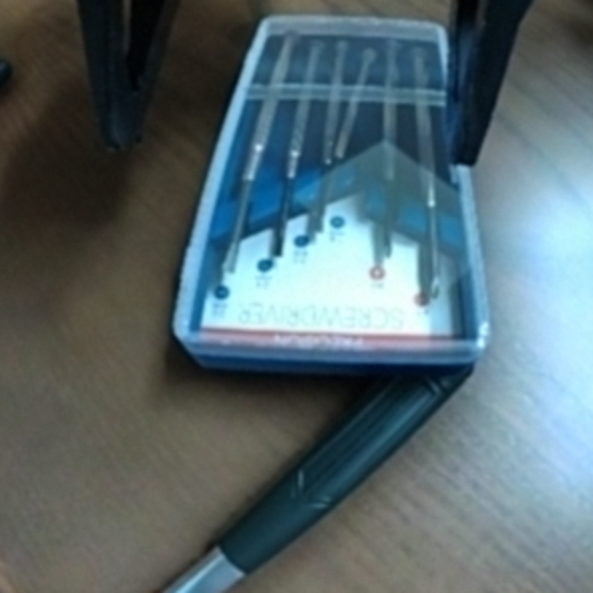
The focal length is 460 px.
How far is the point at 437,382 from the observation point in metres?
0.107

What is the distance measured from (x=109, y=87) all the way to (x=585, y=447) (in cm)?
15.9

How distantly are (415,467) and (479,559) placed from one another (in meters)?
0.032

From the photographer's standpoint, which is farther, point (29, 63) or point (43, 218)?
point (29, 63)

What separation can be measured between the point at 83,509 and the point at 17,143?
0.489ft

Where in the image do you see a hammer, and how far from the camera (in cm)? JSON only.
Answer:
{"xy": [350, 453], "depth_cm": 10.4}

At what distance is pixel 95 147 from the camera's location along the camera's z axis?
16.3 cm

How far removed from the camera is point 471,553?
103 millimetres

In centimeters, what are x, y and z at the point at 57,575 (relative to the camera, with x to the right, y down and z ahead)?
(-7.8, 8.5, 11.1)

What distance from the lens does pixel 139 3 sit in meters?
0.117

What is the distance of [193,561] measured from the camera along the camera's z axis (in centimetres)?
11.1

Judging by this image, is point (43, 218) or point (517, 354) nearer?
point (517, 354)

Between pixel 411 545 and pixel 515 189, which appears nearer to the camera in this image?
pixel 411 545

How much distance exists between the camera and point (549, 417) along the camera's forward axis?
0.368 ft

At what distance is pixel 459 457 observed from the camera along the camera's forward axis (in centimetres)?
11.2

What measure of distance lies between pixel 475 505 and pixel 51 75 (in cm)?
24.5

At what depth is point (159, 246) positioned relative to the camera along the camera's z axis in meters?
0.144

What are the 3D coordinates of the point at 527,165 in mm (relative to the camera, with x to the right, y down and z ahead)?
(80, -46, 141)
